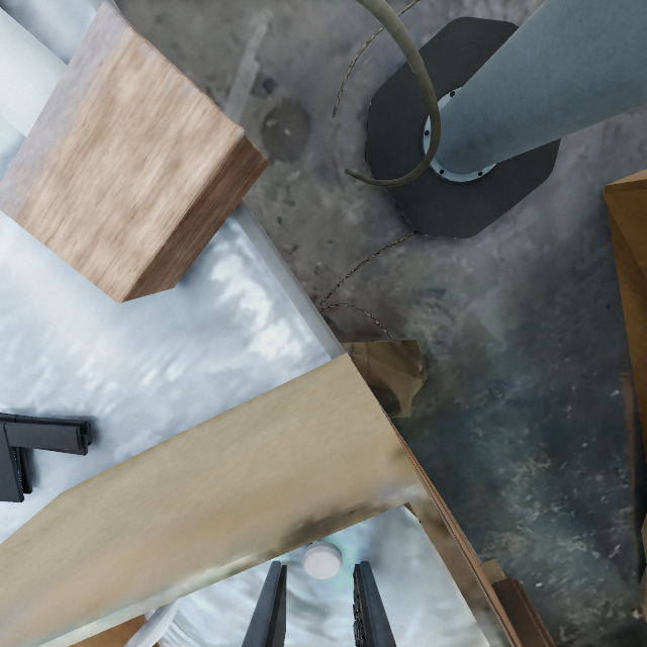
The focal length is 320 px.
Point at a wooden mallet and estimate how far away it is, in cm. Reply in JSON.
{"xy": [124, 128], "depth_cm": 12.1}
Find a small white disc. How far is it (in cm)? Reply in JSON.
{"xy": [321, 561], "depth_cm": 13.2}
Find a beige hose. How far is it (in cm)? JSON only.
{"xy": [417, 66], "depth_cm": 32.7}
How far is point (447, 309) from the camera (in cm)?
97.3
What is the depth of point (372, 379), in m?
1.02
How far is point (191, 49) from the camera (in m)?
0.79
